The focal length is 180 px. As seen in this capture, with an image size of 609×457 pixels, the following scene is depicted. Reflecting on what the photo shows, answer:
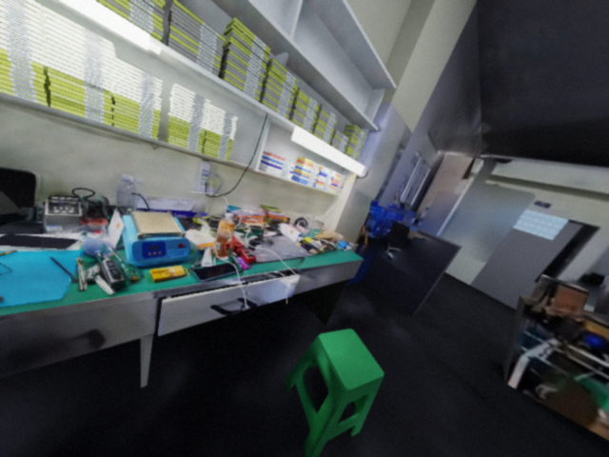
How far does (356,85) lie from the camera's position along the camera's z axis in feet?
4.364

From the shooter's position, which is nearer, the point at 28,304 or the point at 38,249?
the point at 28,304

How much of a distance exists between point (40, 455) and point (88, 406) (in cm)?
14.6

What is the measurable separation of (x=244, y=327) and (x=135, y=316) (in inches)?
39.43

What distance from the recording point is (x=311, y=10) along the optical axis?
945 millimetres

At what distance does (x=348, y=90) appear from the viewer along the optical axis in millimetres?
1311

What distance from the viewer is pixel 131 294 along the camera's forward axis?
50.7 centimetres

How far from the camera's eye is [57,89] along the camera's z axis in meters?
0.517

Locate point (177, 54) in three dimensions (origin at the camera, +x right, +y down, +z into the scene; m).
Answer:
(-0.434, -0.594, 0.603)

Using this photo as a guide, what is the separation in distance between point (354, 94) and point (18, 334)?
6.220 feet

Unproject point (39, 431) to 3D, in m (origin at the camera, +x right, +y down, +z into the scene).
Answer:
(-1.043, 0.800, 0.695)

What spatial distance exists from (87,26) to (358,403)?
2043mm

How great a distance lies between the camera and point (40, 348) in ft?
1.427

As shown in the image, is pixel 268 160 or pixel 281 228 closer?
pixel 268 160

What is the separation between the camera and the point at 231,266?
2.517 feet

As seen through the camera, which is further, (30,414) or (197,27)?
(30,414)

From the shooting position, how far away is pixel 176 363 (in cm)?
104.4
